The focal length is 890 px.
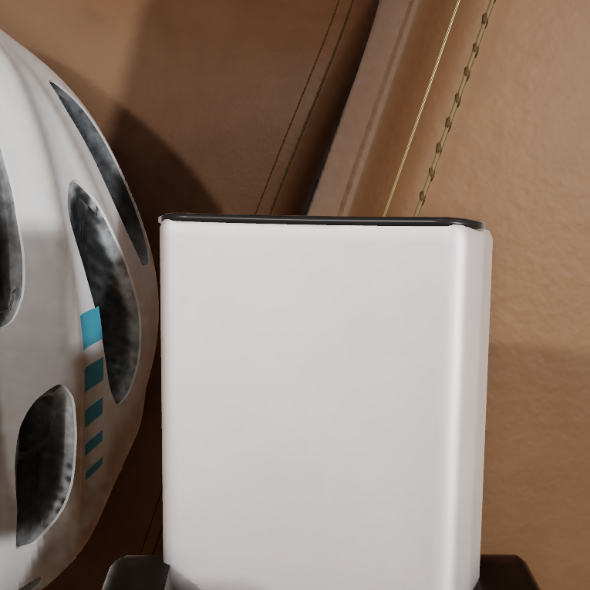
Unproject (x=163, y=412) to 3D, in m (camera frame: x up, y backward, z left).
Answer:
(-0.011, -0.085, 0.013)

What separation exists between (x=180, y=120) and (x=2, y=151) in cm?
10.4

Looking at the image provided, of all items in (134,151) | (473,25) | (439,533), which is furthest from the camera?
(134,151)

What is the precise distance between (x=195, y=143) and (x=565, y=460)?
0.813ft

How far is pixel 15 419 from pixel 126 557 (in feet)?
0.62

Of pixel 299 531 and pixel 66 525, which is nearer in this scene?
pixel 299 531

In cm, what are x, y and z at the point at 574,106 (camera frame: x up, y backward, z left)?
(2.7, -13.0, -4.1)

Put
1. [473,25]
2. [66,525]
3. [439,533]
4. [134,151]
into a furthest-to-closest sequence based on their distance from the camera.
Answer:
1. [134,151]
2. [66,525]
3. [473,25]
4. [439,533]

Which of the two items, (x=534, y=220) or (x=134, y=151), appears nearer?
(x=534, y=220)

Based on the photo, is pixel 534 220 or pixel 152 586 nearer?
pixel 152 586

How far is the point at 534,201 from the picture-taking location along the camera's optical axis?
5.22 inches

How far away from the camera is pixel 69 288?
0.886 ft

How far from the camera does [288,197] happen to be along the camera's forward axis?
36.9 centimetres

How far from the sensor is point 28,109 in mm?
272

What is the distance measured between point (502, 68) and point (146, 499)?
0.32 meters

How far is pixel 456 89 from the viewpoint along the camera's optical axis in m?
0.13

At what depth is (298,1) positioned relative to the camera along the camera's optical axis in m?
0.36

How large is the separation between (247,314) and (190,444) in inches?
0.55

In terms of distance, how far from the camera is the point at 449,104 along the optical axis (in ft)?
0.43

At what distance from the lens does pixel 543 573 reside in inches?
5.66

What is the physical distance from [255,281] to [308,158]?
0.949 ft

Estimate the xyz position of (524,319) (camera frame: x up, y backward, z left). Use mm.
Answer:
(-4, -136, -35)

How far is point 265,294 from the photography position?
0.269ft
